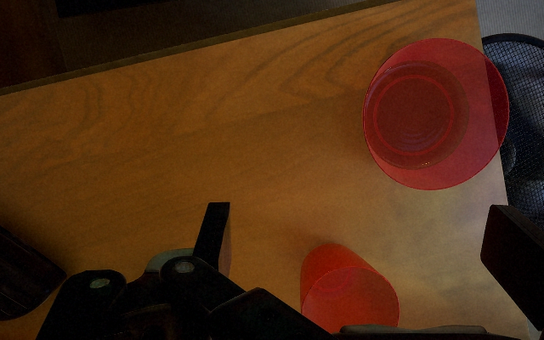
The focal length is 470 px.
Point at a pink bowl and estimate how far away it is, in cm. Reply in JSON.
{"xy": [457, 121], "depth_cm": 42.2}
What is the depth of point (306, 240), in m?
0.43
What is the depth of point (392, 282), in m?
0.44
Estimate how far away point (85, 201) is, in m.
0.41
